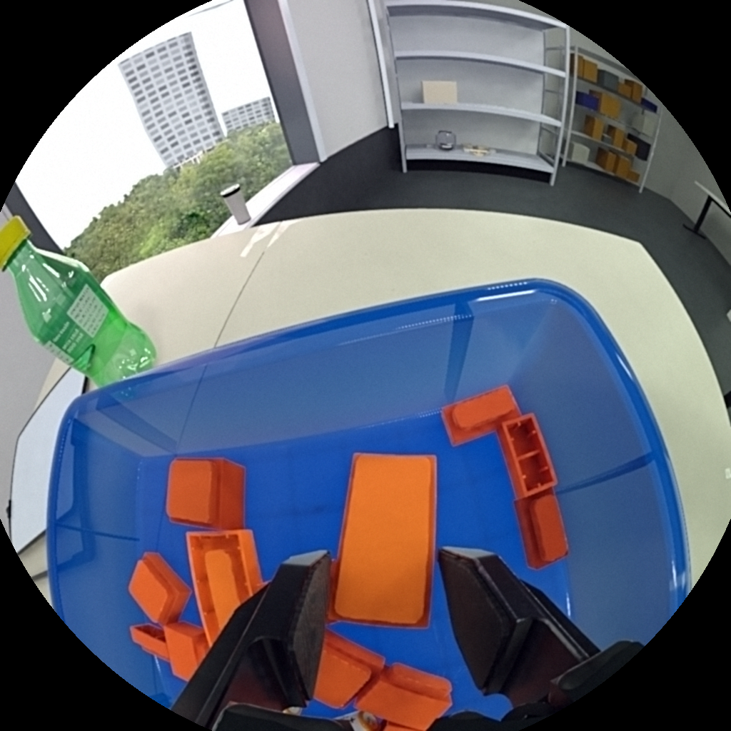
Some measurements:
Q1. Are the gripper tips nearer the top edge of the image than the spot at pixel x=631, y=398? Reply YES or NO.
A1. NO.

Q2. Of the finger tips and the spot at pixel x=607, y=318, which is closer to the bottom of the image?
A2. The finger tips.

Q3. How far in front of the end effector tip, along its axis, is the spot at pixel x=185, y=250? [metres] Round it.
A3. Approximately 0.17 metres.

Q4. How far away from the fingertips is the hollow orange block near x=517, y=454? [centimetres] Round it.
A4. Approximately 7 centimetres.

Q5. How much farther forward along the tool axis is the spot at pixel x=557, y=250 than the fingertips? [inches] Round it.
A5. Approximately 3 inches.

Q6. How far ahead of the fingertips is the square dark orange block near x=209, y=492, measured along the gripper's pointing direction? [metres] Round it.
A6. Approximately 0.01 metres.

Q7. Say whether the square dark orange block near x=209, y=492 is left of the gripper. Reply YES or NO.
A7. YES.

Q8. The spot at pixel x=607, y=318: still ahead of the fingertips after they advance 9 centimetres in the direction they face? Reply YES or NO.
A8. NO.

